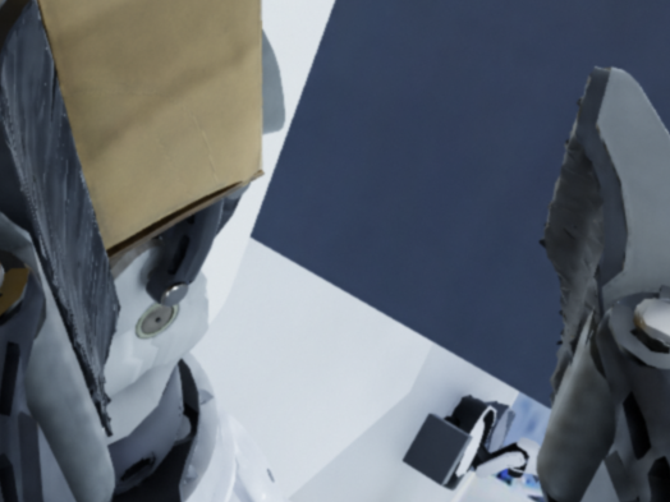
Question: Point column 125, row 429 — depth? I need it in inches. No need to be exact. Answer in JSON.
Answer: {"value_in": 9}

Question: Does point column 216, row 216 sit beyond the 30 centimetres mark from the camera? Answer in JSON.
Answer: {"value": false}

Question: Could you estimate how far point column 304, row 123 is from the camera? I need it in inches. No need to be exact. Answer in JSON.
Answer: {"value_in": 51}

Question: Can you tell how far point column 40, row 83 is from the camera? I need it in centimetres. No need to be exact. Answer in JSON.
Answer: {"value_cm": 10}

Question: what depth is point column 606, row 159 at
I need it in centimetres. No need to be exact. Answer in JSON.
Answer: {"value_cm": 11}

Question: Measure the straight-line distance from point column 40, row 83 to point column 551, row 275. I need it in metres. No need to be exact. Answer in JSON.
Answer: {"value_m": 1.13}

